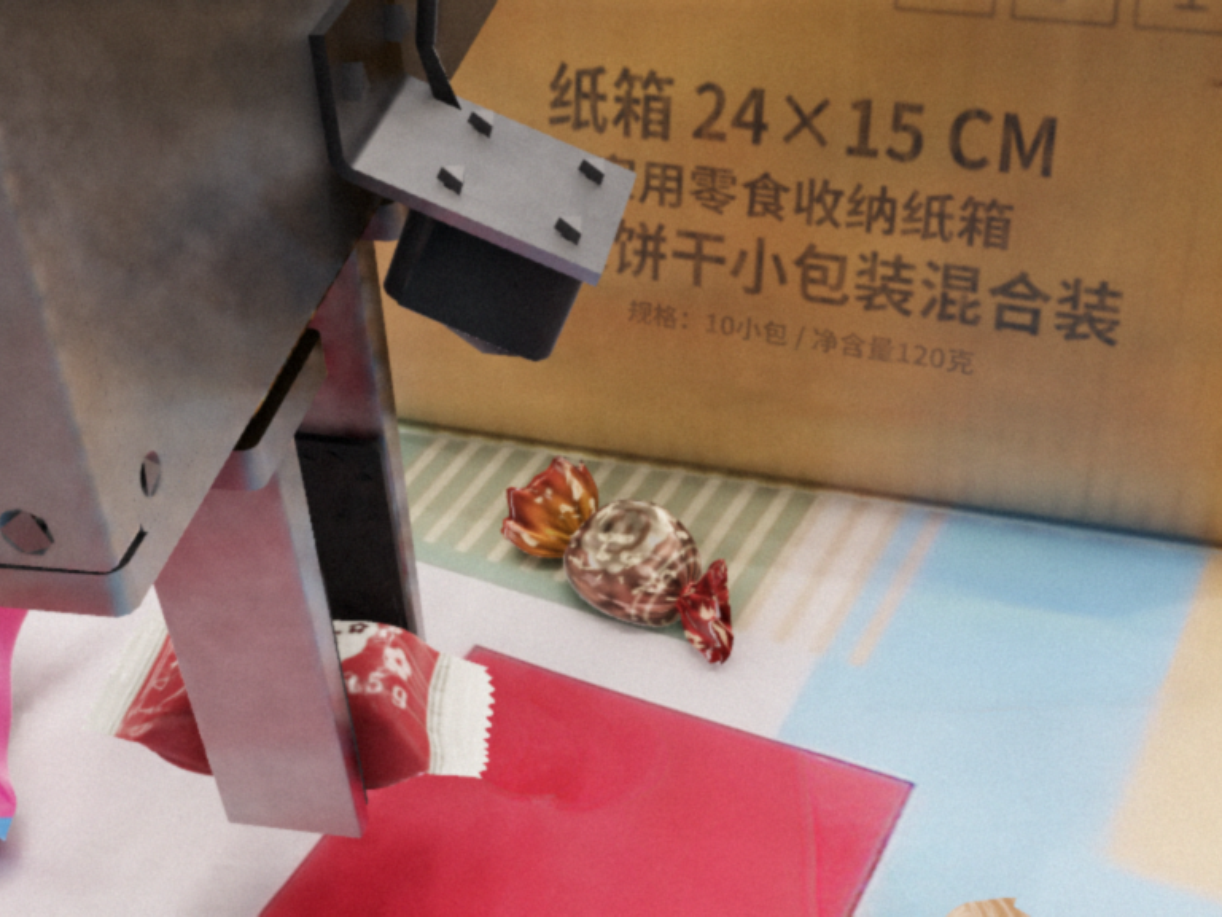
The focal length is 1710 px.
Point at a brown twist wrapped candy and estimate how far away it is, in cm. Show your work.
Location: (616, 573)
Endpoints: (508, 488), (730, 614)
Size in pixels = sqrt((730 - 508)^2 + (614 - 488)^2) = 255 px
Physical size: about 5.8 cm
Depth = focal length * physical size / size in pixels = 1710 * 5.8 / 255 = 38.9 cm
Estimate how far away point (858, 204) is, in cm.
34.4
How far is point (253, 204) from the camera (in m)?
0.188
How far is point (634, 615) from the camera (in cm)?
36.4
